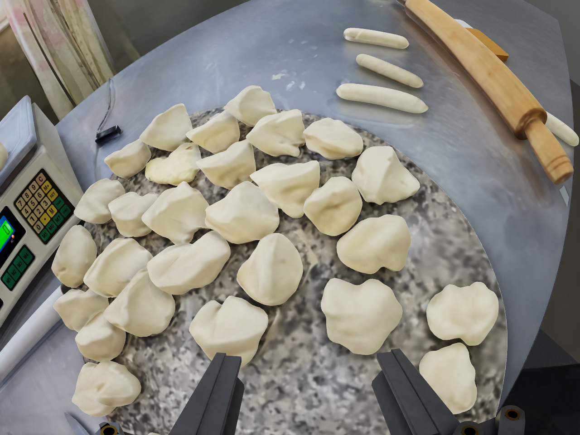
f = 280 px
The scene depth at pixel (437, 400) is 7.8 cm.
The scene depth at the cream dough roll at (371, 64) is 34.9 cm.
The z-distance from the camera to pixel (205, 414) is 7.8 cm.
Looking at pixel (306, 231) and pixel (287, 260), the camera sits closer to pixel (287, 260).
The straight-line distance between pixel (437, 400) and the cream dough roll at (371, 64) is 40.3 cm.
